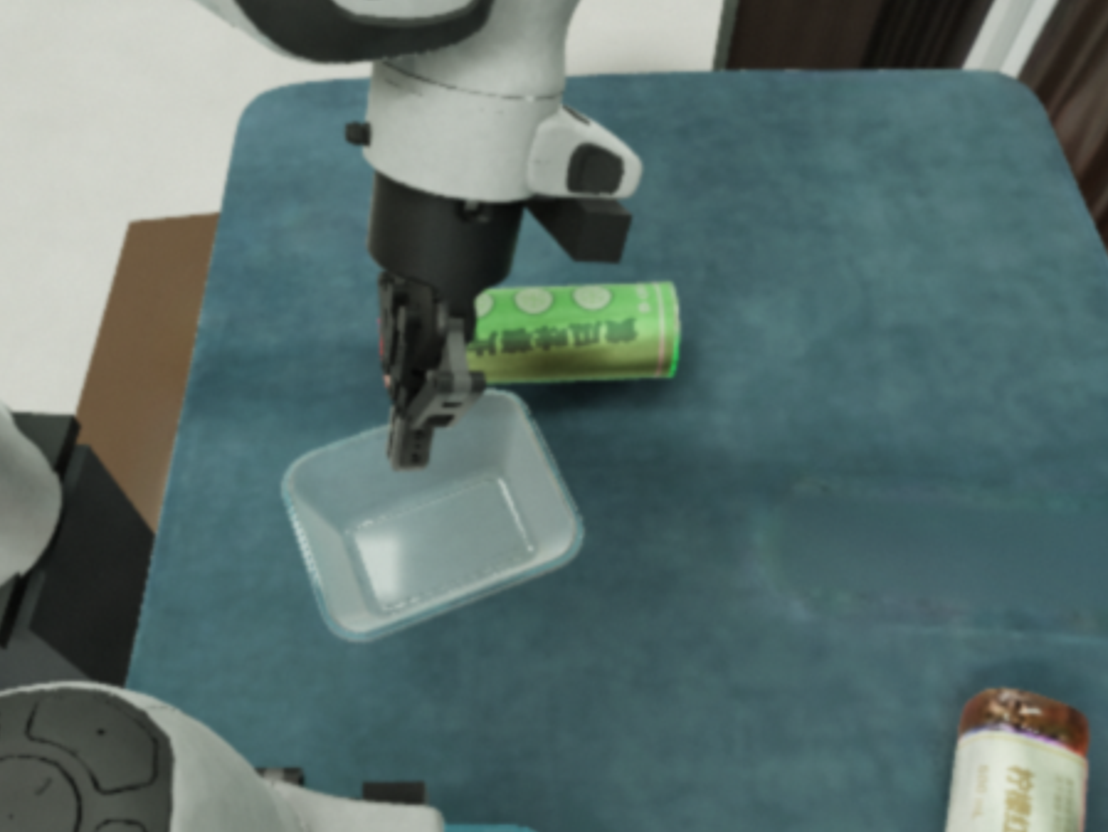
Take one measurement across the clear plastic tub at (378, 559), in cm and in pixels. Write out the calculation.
True size ≈ 14.6 cm
Opposite edges: (303, 560), (555, 466)
Size in the image = √((555 - 303)² + (560 - 466)²) = 269 px
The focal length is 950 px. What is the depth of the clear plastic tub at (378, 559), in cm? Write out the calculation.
Depth = focal length · true size / size in the image = 950 · 14.6 / 269 = 51.6 cm
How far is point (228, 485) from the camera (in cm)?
66.4
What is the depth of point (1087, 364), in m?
0.71
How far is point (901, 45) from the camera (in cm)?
110.6
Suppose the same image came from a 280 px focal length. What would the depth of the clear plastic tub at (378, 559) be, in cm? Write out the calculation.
Depth = focal length · true size / size in the image = 280 · 14.6 / 269 = 15.2 cm
